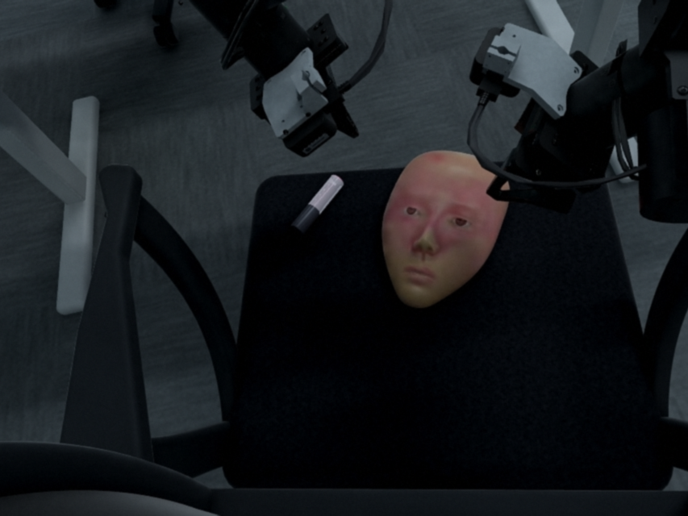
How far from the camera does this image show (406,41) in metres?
1.49

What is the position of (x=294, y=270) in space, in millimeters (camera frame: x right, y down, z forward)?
(-60, 15, 658)

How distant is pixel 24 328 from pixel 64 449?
1173 mm

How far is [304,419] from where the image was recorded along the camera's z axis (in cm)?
57.4

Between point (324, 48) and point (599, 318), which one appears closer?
point (324, 48)

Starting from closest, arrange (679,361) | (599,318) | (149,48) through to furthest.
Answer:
(599,318)
(679,361)
(149,48)

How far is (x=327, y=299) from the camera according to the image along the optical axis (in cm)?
63.3

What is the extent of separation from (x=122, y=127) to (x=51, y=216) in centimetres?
30.6

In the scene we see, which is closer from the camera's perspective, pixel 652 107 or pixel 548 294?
pixel 652 107

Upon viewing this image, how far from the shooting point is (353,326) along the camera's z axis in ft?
2.01

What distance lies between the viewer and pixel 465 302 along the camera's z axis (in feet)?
1.98

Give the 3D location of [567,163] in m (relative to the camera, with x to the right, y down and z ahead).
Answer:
(0.169, -0.071, 0.398)

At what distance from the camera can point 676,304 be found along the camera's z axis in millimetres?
515

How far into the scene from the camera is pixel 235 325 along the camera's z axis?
46.31 inches

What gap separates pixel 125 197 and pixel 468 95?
1.08m

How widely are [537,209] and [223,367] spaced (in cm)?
41.4

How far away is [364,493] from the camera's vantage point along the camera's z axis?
394mm
